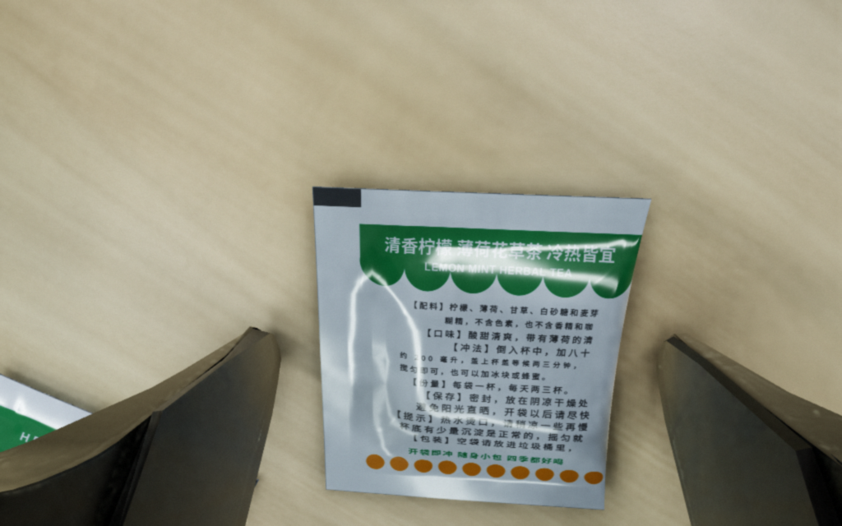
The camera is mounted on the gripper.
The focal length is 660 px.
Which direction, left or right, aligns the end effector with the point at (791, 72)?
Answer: Right
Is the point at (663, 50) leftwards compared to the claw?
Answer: No
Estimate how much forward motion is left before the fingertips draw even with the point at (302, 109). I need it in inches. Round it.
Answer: 1 inch
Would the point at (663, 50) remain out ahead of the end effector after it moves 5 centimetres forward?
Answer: No
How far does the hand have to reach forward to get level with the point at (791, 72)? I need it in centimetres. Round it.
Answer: 3 centimetres
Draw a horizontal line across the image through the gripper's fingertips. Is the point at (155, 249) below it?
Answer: No
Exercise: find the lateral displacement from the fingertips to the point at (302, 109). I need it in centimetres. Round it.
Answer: Left by 3 centimetres
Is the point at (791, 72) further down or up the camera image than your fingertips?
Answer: Up
